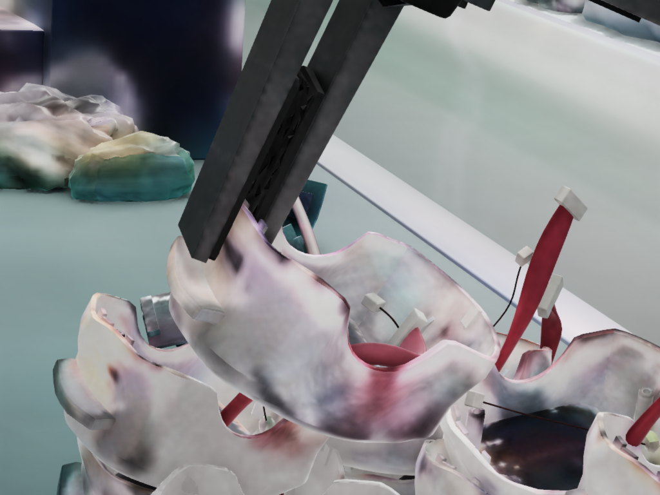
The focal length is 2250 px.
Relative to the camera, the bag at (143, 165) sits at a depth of 1.40 meters.
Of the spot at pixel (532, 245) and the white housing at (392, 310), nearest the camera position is the white housing at (392, 310).
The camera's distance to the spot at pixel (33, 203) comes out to 1.37 meters.
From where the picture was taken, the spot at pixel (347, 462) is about 0.73 meters away.
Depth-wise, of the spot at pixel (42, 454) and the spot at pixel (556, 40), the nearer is the spot at pixel (42, 454).
